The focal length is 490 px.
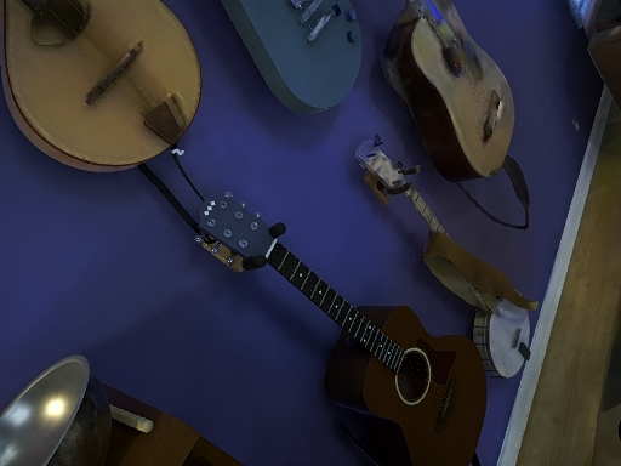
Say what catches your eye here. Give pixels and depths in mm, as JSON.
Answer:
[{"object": "mandolin", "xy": [114, 100], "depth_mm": 784}, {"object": "acoustic guitar", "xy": [450, 103], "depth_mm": 1255}, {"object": "banjo", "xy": [506, 357], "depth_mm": 1522}]

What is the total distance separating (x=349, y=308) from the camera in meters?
1.019

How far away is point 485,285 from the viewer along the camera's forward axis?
1.401 m

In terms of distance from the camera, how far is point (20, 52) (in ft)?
2.307

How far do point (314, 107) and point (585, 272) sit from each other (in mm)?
1590

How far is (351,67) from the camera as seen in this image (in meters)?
1.101

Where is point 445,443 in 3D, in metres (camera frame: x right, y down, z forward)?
(0.329, 0.513, 1.197)

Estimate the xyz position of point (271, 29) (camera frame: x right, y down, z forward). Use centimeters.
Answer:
(-7.5, -38.8, 94.0)

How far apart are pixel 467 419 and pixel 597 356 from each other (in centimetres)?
81.7

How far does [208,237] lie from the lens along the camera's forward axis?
930mm

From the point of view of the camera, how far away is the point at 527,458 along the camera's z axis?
1.693 m

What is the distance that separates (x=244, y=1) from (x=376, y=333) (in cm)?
71.2

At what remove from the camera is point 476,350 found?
131.8 cm

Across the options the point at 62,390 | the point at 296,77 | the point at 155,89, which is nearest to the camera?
the point at 62,390

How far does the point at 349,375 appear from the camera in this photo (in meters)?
1.074

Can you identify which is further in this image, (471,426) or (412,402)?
(471,426)

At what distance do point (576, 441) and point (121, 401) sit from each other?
1.611 metres

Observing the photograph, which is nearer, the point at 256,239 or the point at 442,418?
the point at 256,239
